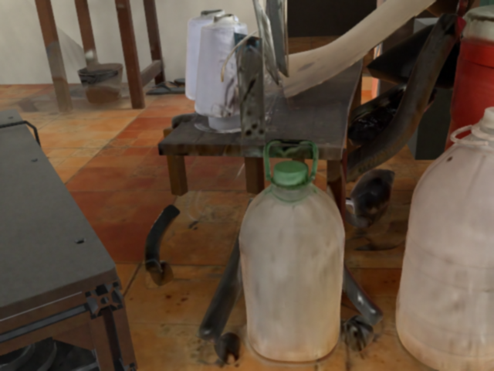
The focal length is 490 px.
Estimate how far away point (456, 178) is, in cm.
65.7
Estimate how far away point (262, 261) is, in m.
0.71
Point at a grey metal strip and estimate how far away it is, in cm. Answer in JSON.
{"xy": [254, 62], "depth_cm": 70.7}
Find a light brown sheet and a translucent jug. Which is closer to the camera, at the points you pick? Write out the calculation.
Light brown sheet: pixel (319, 70), depth ≈ 99.9 cm
Translucent jug: pixel (309, 321), depth ≈ 75.4 cm
Compare the depths: 75.4 < 99.9
Answer: translucent jug
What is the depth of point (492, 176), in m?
0.63
